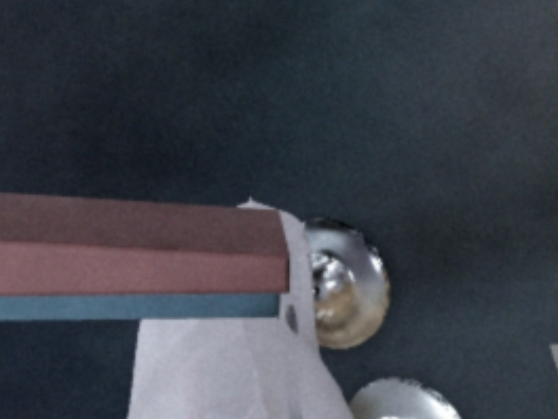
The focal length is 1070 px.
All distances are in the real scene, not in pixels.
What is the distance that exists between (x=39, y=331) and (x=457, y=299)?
226 mm

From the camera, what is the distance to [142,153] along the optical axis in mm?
465

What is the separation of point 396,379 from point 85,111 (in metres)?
0.182

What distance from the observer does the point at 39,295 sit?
0.117 m

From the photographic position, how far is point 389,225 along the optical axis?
0.408 m

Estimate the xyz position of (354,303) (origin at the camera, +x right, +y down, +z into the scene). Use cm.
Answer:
(2.9, 3.7, 41.8)

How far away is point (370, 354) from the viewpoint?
1.397 feet

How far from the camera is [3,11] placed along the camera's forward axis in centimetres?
49.0

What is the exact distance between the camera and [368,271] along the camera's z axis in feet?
1.355

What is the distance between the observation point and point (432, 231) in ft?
1.311

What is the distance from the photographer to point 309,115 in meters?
0.416

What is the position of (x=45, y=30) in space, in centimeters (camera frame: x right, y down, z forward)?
(-10.6, -8.1, 47.9)

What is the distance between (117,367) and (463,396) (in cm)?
17.4

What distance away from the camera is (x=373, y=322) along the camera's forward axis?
418mm

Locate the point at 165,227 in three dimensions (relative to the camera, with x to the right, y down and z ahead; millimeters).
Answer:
(-13, 2, 125)
